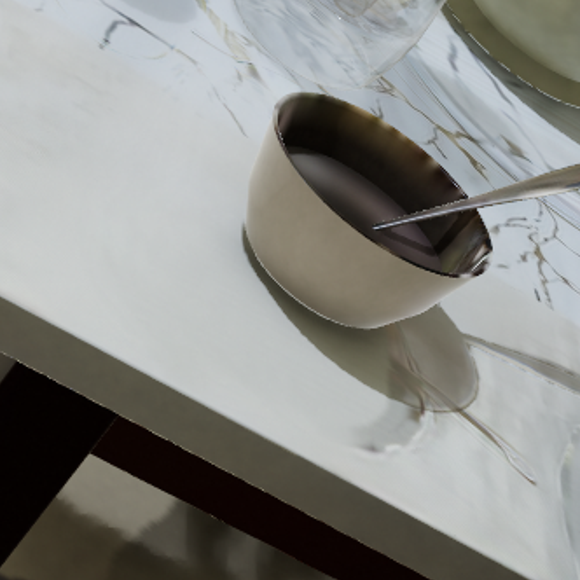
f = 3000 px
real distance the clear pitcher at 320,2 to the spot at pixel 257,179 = 0.21 m
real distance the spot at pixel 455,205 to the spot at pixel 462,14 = 0.41 m
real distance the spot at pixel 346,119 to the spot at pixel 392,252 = 0.13 m
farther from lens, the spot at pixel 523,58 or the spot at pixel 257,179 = the spot at pixel 523,58
